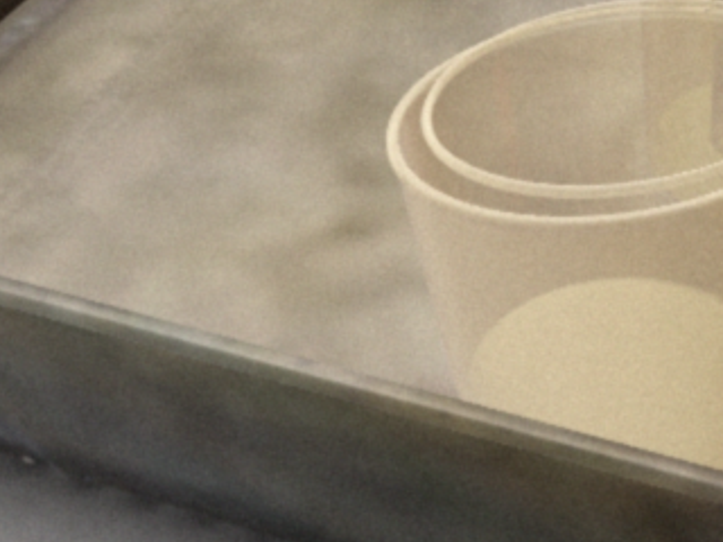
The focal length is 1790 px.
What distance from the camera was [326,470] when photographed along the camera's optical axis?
26.2 centimetres

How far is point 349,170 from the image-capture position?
0.36 m

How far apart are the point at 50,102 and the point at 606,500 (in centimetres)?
19.6

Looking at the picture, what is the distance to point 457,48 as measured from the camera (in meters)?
0.40

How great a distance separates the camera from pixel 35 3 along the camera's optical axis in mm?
425

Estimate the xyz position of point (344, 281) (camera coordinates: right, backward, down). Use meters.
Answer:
(-0.003, -0.334, 0.002)

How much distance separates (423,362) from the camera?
315 mm

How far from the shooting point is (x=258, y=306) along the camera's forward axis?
33.0cm

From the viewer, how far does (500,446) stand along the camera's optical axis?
0.774 ft

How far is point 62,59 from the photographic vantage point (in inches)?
15.89

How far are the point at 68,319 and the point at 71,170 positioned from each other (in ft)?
0.38

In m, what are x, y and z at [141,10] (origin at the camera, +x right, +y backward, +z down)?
(-0.052, -0.419, -0.061)

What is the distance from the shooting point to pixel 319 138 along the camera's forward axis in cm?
37.2

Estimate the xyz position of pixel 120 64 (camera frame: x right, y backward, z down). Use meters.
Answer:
(-0.054, -0.401, -0.046)
